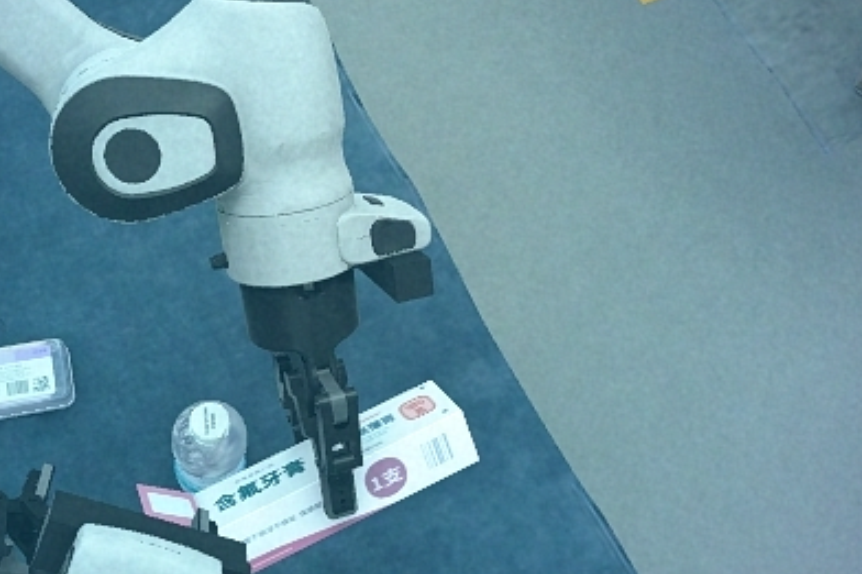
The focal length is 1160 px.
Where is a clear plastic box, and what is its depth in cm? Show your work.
Pixel: (3, 385)
Opposite edges: (9, 345), (20, 413)
Span in the image = sqrt((20 - 9)^2 + (413 - 345)^2) = 69 px
Physical span ≈ 6.2 cm
Distance from the camera = focal length * physical span / span in the image = 1160 * 6.2 / 69 = 104.2 cm
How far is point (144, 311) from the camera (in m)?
1.093
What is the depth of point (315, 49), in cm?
68.3
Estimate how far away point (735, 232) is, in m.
2.057
